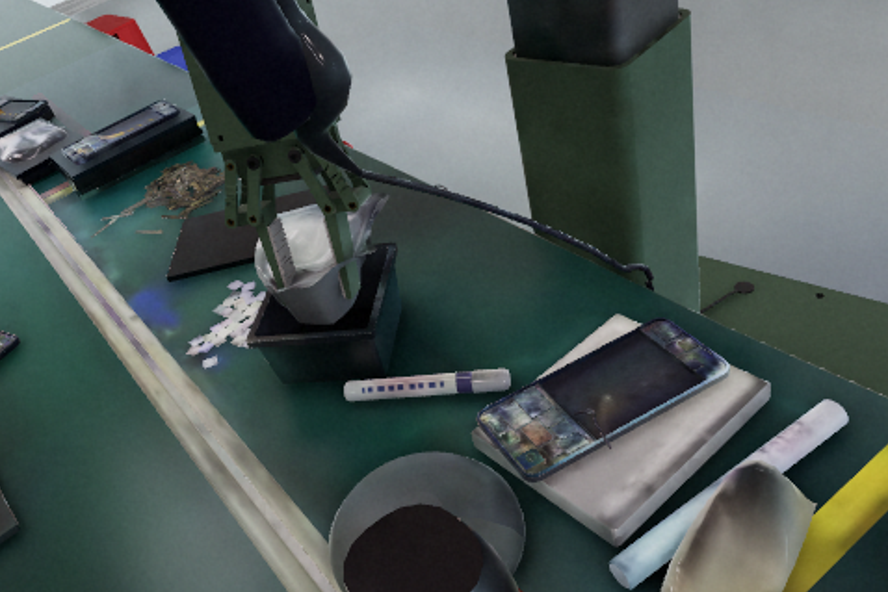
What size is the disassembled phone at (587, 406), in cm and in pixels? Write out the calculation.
Physical span ≈ 17.1 cm
Edges: (501, 452), (705, 345)
Span in the image = √((705 - 501)² + (452 - 345)²) = 230 px
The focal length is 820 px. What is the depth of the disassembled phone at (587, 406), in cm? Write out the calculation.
Distance from the camera = focal length · physical span / span in the image = 820 · 17.1 / 230 = 61.0 cm
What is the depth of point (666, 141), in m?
0.873
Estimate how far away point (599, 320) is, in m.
0.676
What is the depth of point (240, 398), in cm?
71.5
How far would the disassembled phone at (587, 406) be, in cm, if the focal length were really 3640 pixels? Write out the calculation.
Distance from the camera = focal length · physical span / span in the image = 3640 · 17.1 / 230 = 270.6 cm
